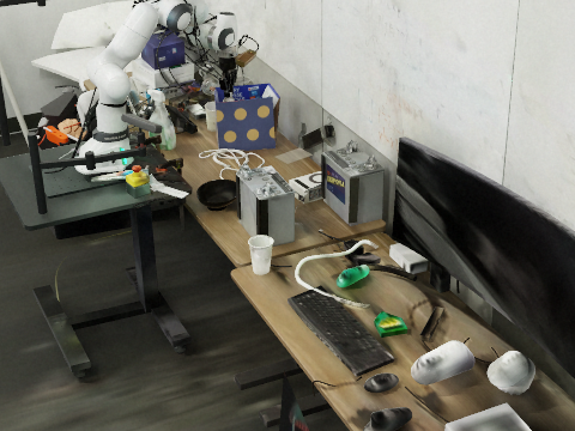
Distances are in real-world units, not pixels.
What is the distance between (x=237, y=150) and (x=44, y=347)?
1134 mm

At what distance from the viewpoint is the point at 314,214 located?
13.061 feet

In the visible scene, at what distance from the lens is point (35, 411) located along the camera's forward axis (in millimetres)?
3932

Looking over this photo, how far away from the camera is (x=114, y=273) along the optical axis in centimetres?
478.2

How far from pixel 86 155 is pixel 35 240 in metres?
1.55

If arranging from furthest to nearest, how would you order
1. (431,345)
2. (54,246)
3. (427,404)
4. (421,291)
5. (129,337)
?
(54,246), (129,337), (421,291), (431,345), (427,404)

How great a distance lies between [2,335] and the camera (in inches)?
171.83

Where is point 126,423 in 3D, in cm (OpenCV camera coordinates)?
(-58.7, 75.7, 386.5)

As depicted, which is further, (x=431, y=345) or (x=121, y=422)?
(x=121, y=422)

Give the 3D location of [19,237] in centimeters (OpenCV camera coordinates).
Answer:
(-128.7, 10.7, 508.6)

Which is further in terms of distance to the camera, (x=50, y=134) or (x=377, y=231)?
(x=50, y=134)

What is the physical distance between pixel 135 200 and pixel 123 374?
2.441ft

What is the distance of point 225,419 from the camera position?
3876 mm

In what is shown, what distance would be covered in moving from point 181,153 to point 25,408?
1.23 meters

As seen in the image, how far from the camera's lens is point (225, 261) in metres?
4.86

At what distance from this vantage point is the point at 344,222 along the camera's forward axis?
3.93 meters

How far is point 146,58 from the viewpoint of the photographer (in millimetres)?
4999
